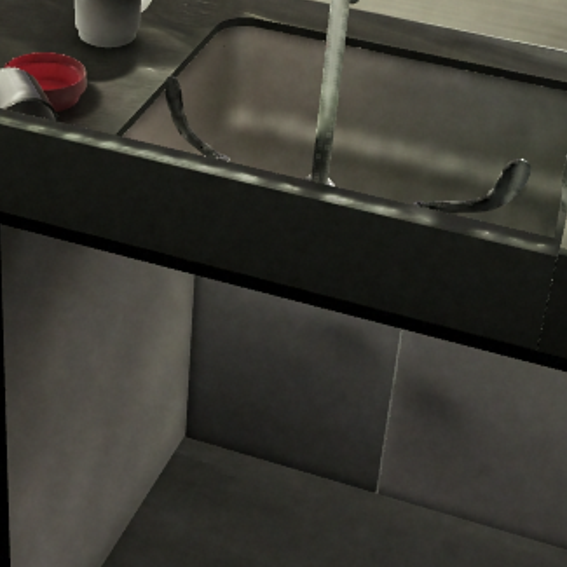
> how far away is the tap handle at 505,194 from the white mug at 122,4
0.57 metres
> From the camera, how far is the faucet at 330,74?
1.43 metres
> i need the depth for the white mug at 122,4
1.81 metres
